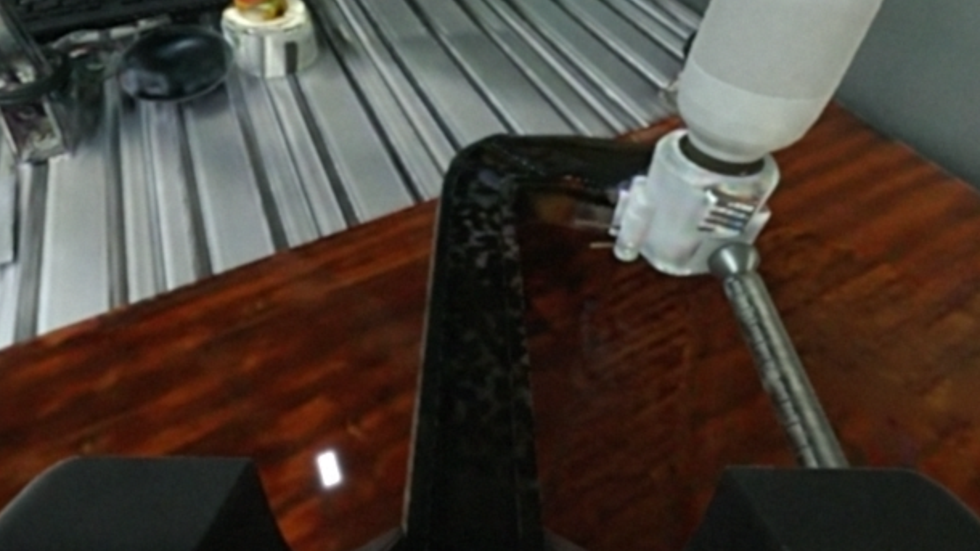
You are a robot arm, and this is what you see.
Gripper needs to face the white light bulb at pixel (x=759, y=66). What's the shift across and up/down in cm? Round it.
9cm right, 12cm up.

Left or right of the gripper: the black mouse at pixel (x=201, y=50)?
Left.

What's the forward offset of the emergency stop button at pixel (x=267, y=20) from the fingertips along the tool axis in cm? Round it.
About 28cm.

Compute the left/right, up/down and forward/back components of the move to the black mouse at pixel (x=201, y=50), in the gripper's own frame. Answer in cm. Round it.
17cm left, 12cm up, 25cm forward.

